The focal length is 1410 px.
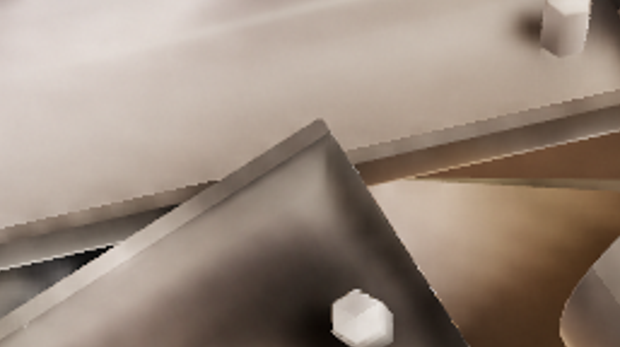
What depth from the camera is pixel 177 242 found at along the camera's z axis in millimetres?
132

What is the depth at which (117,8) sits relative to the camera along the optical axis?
0.509ft

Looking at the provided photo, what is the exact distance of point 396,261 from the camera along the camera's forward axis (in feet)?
0.443

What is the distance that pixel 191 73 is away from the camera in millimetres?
155

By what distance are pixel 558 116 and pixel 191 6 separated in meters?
0.043

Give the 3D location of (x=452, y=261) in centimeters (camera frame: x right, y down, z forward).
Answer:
(2.0, 1.3, 20.9)

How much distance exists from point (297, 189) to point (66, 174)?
2.9 centimetres

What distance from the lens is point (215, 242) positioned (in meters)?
0.134

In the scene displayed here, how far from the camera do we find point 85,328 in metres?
0.135

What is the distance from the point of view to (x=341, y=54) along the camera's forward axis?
156mm

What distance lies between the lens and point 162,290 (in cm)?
13.6

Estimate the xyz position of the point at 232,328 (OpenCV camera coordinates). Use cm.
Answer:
(-0.7, 1.5, 13.6)

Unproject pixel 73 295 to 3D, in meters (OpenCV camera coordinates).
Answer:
(-0.022, 0.011, 0.130)

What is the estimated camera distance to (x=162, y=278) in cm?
13.5
